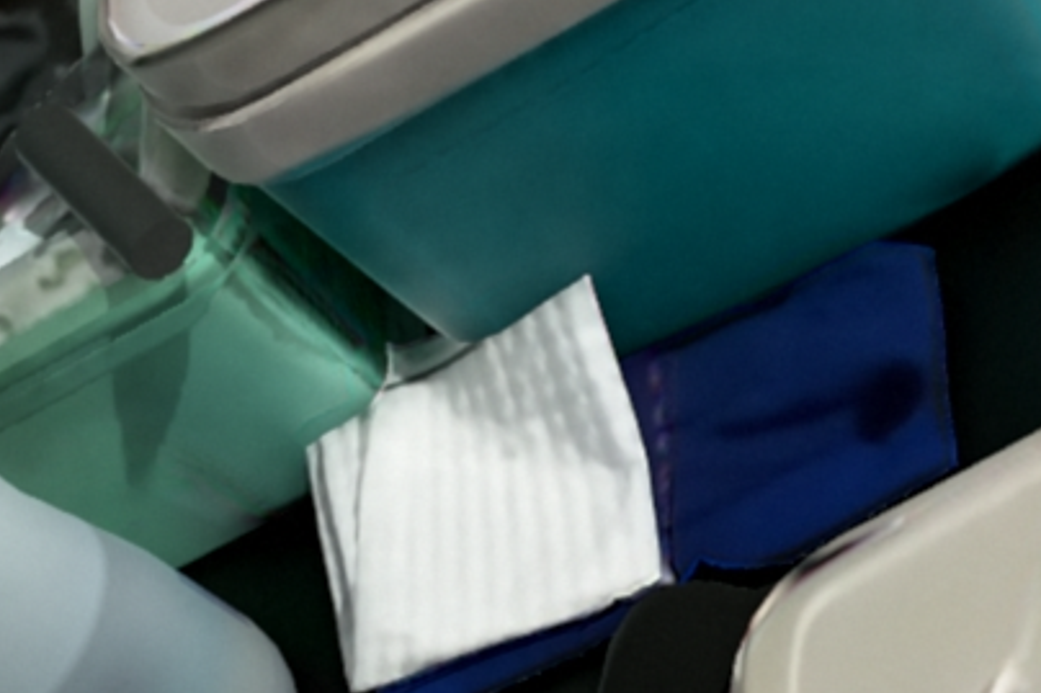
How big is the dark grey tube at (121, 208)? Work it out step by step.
True span ~ 6.3 cm
Edge pixels: (28, 115), (180, 267)
Span in the image = sqrt((180 - 28)**2 + (267 - 115)**2) = 215 px
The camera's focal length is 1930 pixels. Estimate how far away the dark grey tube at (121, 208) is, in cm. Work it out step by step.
Depth = focal length * true span / span in the image = 1930 * 6.3 / 215 = 56.6 cm
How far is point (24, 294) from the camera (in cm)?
56.4
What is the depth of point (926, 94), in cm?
53.9
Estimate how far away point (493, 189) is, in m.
0.545
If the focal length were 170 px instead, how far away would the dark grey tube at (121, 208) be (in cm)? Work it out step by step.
Depth = focal length * true span / span in the image = 170 * 6.3 / 215 = 5.0 cm
